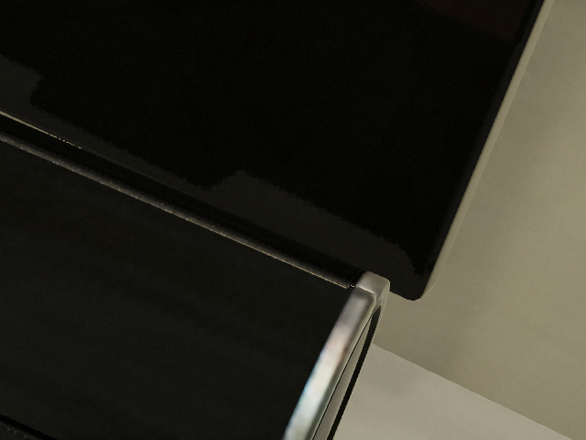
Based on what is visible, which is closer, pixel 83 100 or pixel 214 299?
pixel 214 299

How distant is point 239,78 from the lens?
64.8 centimetres

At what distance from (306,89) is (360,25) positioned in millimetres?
22

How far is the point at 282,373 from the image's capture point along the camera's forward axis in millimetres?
498

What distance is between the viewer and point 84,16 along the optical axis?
2.154ft

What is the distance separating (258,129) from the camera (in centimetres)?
65.0

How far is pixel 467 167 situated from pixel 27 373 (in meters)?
0.17

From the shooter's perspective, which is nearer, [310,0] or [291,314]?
[291,314]

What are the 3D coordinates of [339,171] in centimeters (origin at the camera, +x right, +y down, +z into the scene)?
(1.2, -1.2, 64.6)

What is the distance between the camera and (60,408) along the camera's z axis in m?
0.50

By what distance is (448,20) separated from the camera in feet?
2.06

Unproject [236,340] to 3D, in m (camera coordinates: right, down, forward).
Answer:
(-0.011, 0.024, 0.500)

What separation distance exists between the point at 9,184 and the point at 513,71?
165 mm

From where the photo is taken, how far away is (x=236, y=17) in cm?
64.5

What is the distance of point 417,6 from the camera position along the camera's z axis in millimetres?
630

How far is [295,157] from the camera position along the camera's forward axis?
25.55 inches

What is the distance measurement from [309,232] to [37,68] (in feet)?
0.28

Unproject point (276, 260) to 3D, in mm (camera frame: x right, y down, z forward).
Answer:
(-3, 8, 513)

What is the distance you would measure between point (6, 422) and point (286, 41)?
6.81 inches

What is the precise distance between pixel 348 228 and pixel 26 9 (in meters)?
0.10

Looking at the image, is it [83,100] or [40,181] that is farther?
[83,100]
